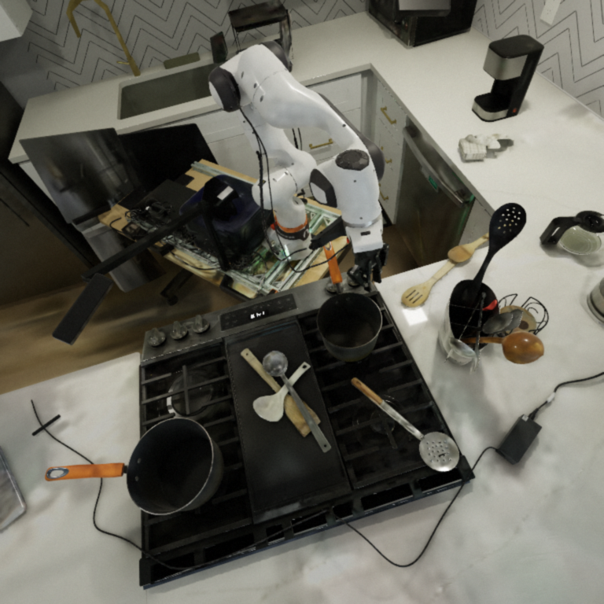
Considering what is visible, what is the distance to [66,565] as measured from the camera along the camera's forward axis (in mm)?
828

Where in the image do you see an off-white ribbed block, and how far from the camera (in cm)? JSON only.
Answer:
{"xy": [467, 154], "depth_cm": 136.4}

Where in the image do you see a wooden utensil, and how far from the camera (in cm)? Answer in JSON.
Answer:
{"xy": [455, 254], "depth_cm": 114.5}

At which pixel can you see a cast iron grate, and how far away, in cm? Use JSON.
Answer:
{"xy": [342, 447], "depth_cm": 88.3}

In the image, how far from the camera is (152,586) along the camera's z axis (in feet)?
2.551

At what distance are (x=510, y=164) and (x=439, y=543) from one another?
129.7 centimetres

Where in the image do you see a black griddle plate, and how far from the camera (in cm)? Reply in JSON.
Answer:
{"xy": [285, 485], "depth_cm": 83.8}

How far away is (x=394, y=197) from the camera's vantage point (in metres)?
2.156

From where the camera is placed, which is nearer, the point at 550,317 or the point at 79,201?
the point at 550,317

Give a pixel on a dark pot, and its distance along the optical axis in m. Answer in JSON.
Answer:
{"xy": [158, 475], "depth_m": 0.868}

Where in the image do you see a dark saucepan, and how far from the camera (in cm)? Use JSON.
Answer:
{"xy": [339, 316], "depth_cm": 104.9}

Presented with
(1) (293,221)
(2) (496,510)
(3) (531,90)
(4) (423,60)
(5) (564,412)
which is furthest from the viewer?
(4) (423,60)

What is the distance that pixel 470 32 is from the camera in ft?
6.363

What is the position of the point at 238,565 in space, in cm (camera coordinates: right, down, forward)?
(-14.0, 58.4, 78.8)

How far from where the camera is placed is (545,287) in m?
1.060

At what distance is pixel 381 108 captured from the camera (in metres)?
1.909

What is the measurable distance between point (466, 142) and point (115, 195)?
164.0 cm

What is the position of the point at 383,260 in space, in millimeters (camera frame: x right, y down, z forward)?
(212, -108, 927)

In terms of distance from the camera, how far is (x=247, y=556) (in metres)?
0.795

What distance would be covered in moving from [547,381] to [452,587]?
53.4 cm

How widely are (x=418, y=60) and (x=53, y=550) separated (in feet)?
7.924

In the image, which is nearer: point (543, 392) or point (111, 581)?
point (111, 581)

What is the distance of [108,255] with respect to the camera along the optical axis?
1.758m
